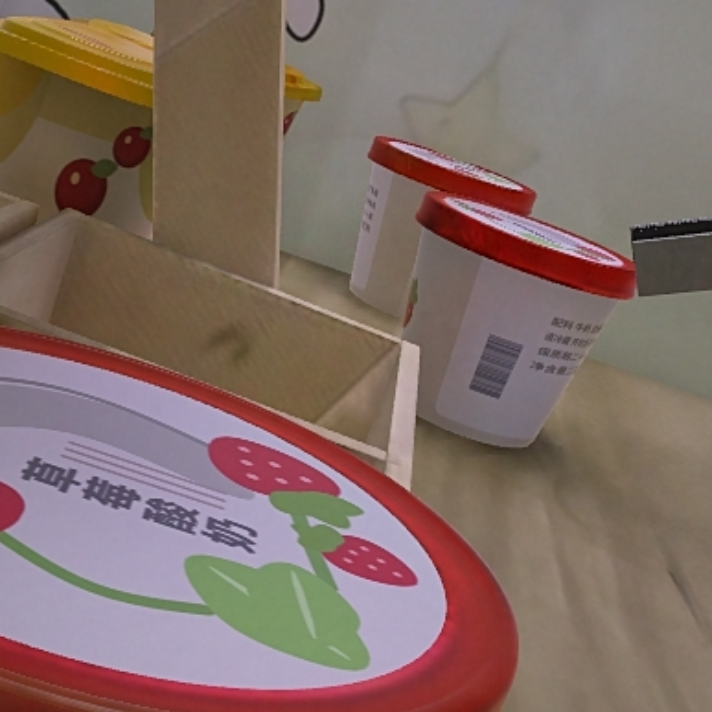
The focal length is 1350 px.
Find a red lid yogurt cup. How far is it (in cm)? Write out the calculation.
Location: (492, 315)
Endpoints: (405, 317), (570, 379)
Size in pixels = √((570 - 405)² + (379 - 317)²) = 176 px
True size ≈ 7.6 cm
Depth = focal length · true size / size in pixels = 1350 · 7.6 / 176 = 58.3 cm
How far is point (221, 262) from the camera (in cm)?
47.8
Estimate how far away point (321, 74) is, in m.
0.827
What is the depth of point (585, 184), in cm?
82.6
